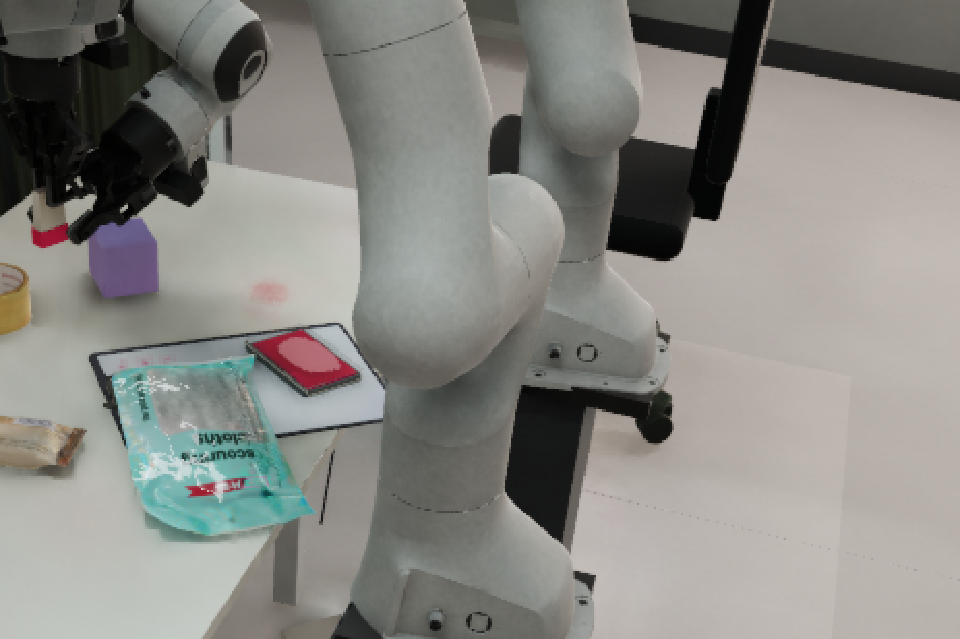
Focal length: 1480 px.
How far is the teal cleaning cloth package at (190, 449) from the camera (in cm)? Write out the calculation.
Real size ≈ 15.5 cm
Edge pixels: (130, 463), (272, 431)
Apparent size = √((272 - 130)² + (463 - 431)²) = 146 px
Depth = focal length × real size / apparent size = 1480 × 15.5 / 146 = 157.1 cm
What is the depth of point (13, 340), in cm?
168.0
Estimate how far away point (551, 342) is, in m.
1.682
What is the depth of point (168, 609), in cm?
133.5
